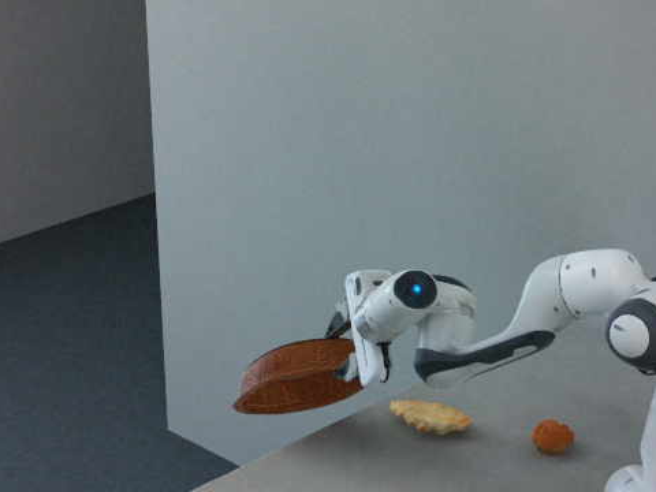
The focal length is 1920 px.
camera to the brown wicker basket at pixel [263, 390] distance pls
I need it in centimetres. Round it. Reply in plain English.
Approximately 375 centimeters.
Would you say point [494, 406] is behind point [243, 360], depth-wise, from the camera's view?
nope
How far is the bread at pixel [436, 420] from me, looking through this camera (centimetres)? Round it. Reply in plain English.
Approximately 366 centimeters.
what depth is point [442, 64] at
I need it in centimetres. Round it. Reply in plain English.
Roughly 422 centimeters from the viewpoint.
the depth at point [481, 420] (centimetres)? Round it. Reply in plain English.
Approximately 372 centimeters.
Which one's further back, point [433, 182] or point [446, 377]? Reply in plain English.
The more distant is point [433, 182].
